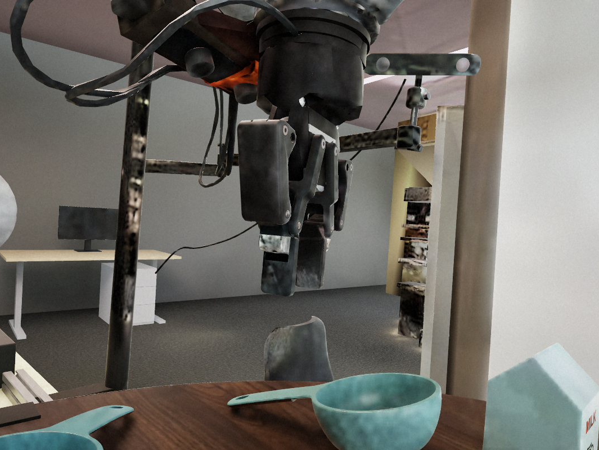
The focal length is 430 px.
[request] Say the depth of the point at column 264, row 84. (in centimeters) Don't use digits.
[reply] twenty-eight centimetres
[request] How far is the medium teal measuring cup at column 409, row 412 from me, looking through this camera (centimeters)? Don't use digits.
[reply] twenty-four centimetres
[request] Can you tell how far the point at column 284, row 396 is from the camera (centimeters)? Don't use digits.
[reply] thirty centimetres
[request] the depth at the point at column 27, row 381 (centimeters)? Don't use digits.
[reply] eighty-three centimetres
